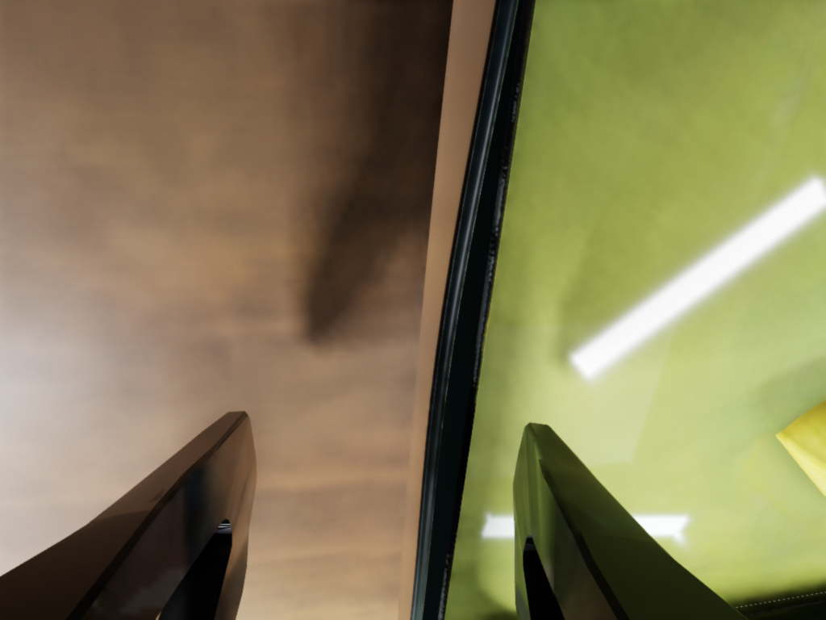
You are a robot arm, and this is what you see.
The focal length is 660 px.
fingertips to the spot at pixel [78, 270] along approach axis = 14mm
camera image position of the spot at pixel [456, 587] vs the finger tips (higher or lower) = lower
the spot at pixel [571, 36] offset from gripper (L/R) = 24mm to the right
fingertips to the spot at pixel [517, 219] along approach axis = 17mm
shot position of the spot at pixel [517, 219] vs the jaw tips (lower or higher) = higher
